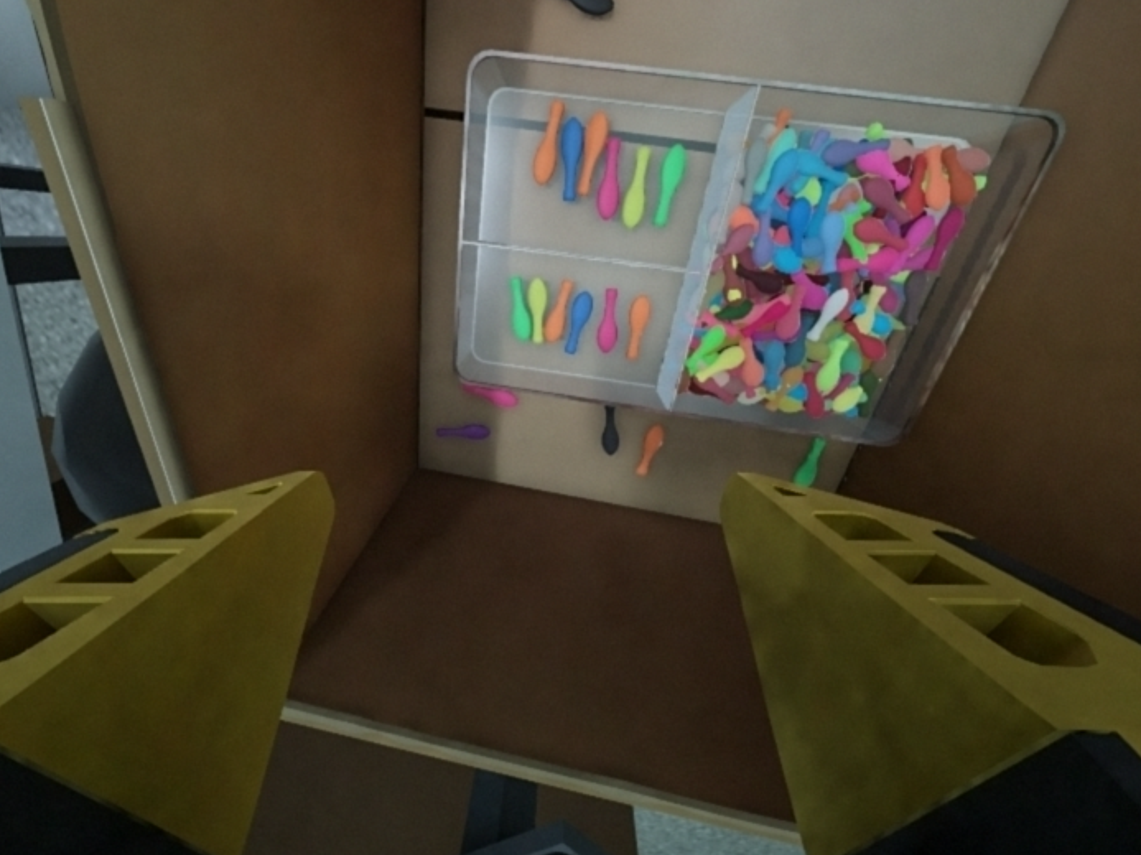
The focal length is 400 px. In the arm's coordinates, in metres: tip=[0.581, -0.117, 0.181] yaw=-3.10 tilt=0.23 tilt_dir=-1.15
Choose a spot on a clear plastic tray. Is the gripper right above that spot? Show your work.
Clear plastic tray: pixel (542, 231)
Where the gripper would land: (558, 319)
Gap right in the image ≈ -0.012 m
Gap up in the image ≈ 0.062 m
Image right, in the arm's axes = (cos(yaw), sin(yaw)) = (cos(-3.10), sin(-3.10)) = (-0.999, -0.042)
Image up, in the arm's axes = (-sin(yaw), cos(yaw)) = (0.042, -0.999)
Move = gap right × image right + gap up × image up = -0.012 × (-0.999, -0.042) + 0.062 × (0.042, -0.999) = (0.015, -0.061) m
Target = tip + move = (0.581, -0.117) + (0.015, -0.061) = (0.596, -0.178) m
Length of the move = √(0.015² + (-0.061)²) = 0.063 m
Lined up (within 0.02 m)? 0.063 ≥ 0.02, so no
